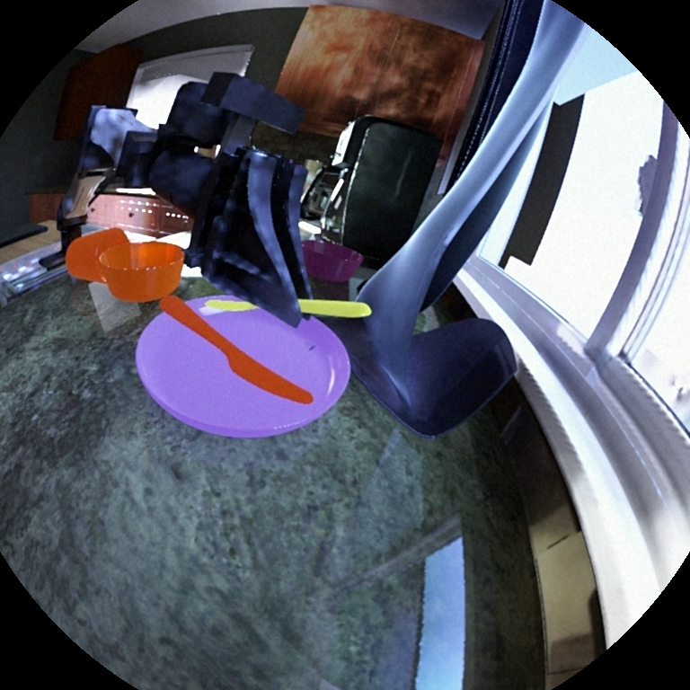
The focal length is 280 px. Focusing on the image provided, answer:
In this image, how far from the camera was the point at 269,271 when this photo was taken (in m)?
0.184

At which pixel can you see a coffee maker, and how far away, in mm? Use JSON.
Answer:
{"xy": [378, 230], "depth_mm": 582}

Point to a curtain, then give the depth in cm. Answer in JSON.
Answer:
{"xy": [443, 361], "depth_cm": 25.5}

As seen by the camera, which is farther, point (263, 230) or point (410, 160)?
point (410, 160)

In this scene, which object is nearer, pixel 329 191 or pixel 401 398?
pixel 401 398

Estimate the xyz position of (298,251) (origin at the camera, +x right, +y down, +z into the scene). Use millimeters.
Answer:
(-35, -70, 198)

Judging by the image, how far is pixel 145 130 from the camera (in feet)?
0.629

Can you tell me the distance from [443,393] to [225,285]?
20.9 cm

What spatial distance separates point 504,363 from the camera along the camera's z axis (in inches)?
8.90

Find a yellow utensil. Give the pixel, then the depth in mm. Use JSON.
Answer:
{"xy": [361, 307], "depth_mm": 176}

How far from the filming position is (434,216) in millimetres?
222

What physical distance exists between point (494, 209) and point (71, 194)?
0.770 m

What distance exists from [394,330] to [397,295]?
0.036 meters

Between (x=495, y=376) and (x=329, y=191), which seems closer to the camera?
(x=495, y=376)

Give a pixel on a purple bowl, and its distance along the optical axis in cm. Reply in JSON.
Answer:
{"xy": [315, 254], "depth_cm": 44.4}

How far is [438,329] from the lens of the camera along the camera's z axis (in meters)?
0.262

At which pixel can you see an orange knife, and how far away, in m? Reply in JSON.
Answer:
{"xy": [182, 313], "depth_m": 0.223}

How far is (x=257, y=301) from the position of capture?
194 mm

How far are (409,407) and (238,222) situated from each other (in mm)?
202

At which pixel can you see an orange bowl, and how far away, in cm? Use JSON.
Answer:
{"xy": [126, 267], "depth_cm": 28.8}

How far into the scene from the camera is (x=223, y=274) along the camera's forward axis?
0.198 metres

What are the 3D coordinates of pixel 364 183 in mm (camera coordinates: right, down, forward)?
(41, -341, 518)

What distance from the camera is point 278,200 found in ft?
0.609
